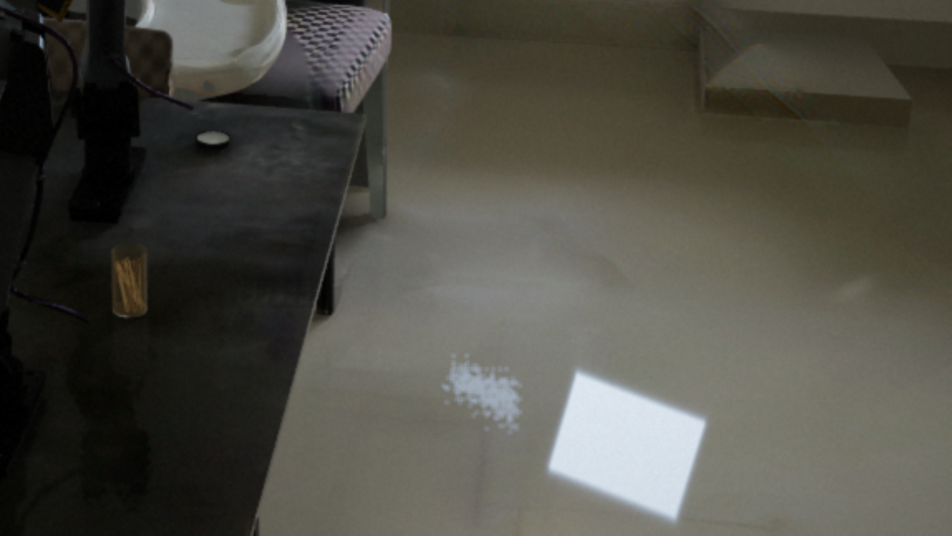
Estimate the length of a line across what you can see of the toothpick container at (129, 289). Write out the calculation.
Real size ≈ 8.7 cm
Edge pixels: (129, 243), (129, 316)
Size in the image = 316 - 243 = 73 px
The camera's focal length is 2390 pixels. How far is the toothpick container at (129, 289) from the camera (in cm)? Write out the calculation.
Depth = focal length * real size / size in the image = 2390 * 8.7 / 73 = 284.8 cm
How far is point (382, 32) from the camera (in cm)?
452.8
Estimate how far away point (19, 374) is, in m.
2.588
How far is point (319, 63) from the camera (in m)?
4.358
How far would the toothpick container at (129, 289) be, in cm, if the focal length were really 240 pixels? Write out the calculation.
Depth = focal length * real size / size in the image = 240 * 8.7 / 73 = 28.6 cm
